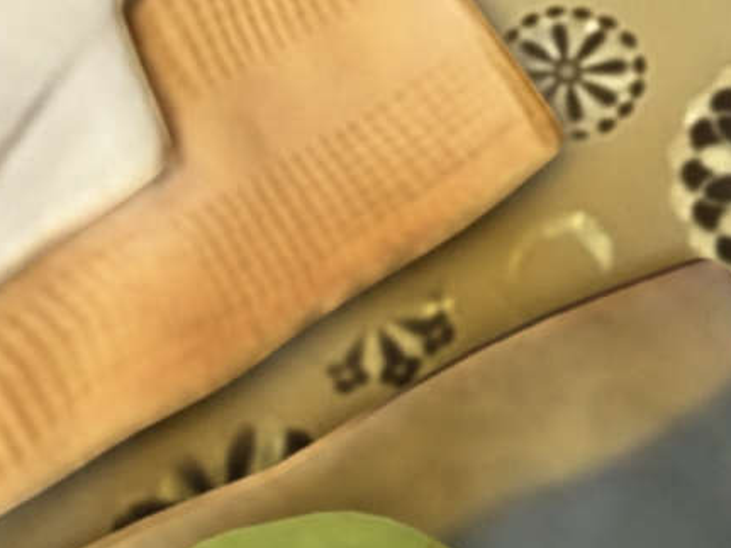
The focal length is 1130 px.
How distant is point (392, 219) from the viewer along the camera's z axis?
11.13 inches

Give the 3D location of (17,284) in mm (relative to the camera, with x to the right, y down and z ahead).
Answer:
(-79, 2, 253)

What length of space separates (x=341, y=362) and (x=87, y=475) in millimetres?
69

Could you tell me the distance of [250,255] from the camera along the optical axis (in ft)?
0.89

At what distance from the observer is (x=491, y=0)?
12.17 inches

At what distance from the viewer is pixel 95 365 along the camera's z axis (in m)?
0.26

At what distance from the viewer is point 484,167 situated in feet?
0.93

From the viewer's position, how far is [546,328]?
255mm

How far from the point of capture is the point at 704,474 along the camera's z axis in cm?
24.1

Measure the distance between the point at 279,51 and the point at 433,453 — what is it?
108mm

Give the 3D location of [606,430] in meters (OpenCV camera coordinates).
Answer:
(0.052, 0.034, 0.246)

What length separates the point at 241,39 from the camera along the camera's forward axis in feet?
0.90

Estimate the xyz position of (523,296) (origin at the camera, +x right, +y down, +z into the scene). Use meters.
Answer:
(0.040, 0.006, 0.288)

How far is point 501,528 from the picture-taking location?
0.24 meters

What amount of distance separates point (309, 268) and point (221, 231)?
2.5 cm

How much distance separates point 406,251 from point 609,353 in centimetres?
6.0
